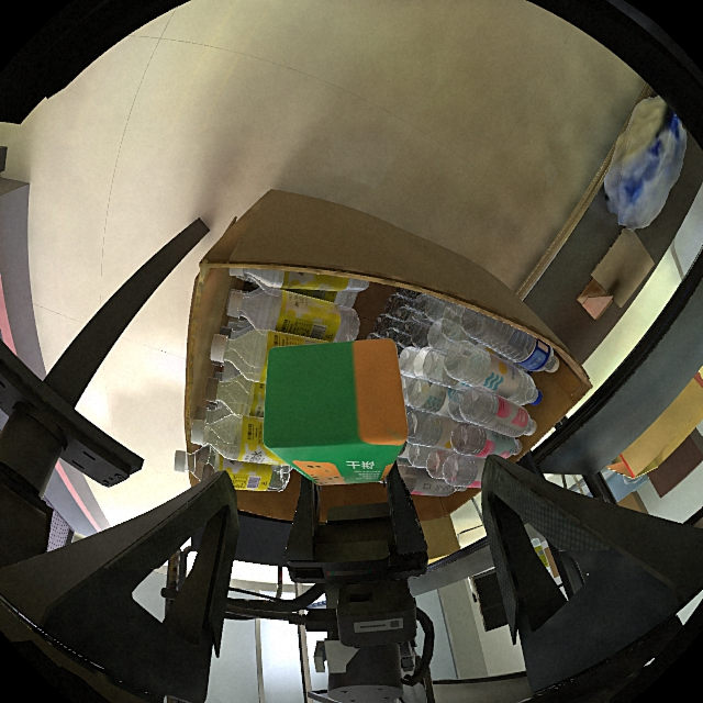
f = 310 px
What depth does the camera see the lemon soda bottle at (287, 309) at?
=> The camera sees the lemon soda bottle at (287, 309) at a depth of 35.8 centimeters.
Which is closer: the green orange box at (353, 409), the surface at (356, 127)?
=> In this photo, of the green orange box at (353, 409) and the surface at (356, 127), the one closer to the camera is the green orange box at (353, 409).
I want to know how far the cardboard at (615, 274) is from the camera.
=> Measured from the camera, the cardboard at (615, 274) is 69.1 centimeters away.
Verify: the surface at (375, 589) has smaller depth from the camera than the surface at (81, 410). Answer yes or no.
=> yes
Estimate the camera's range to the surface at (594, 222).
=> By my estimate, the surface at (594, 222) is 59.1 centimeters from the camera.
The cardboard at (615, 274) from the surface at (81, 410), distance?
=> Straight-line distance, the cardboard at (615, 274) to the surface at (81, 410): 200.2 centimeters.
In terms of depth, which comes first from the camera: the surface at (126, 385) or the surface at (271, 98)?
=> Measured from the camera, the closer of the surface at (126, 385) and the surface at (271, 98) is the surface at (271, 98).
